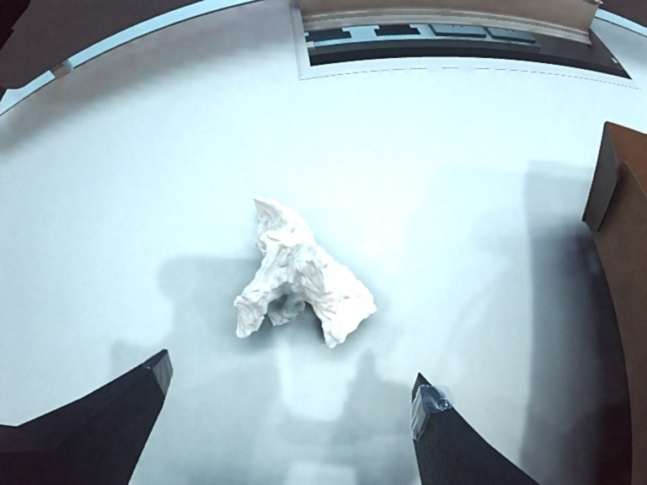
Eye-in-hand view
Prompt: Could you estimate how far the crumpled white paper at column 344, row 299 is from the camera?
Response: Approximately 13.4 centimeters.

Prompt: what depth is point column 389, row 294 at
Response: Maybe 15.9 centimeters.

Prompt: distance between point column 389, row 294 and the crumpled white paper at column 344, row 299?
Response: 3.5 centimeters

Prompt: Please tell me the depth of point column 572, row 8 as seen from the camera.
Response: Approximately 22.4 centimeters.

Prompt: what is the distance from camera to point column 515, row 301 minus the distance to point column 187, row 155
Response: Looks like -4.9 centimeters.

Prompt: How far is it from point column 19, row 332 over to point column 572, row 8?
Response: roughly 65.2 centimeters

